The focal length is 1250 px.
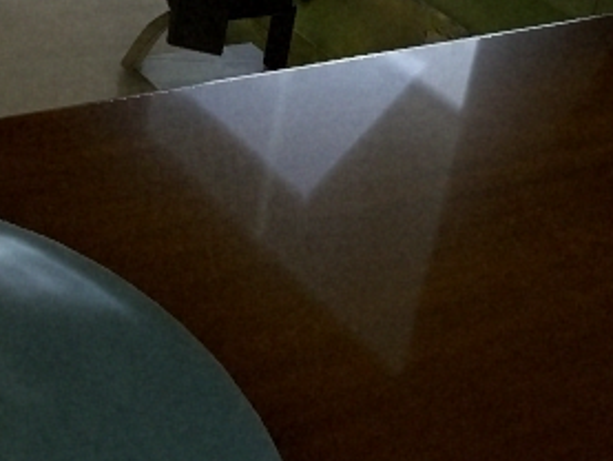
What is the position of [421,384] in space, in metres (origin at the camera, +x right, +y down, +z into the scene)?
(0.016, 0.021, 0.174)

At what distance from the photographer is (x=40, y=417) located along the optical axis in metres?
0.121

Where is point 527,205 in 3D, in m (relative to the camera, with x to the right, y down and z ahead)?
(0.038, -0.005, 0.219)

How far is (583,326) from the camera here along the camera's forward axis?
19.1 centimetres

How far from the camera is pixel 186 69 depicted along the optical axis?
1.972 feet

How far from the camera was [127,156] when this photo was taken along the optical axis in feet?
0.690

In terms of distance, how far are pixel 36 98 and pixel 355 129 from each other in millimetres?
353

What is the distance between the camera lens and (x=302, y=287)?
18.8 centimetres

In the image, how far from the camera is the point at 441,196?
0.217 meters

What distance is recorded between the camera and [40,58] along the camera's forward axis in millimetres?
590

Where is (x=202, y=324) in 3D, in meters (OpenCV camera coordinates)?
(-0.015, 0.013, 0.177)

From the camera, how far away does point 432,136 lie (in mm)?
234

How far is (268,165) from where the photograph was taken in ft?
0.707

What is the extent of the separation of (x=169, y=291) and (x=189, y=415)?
4.9cm
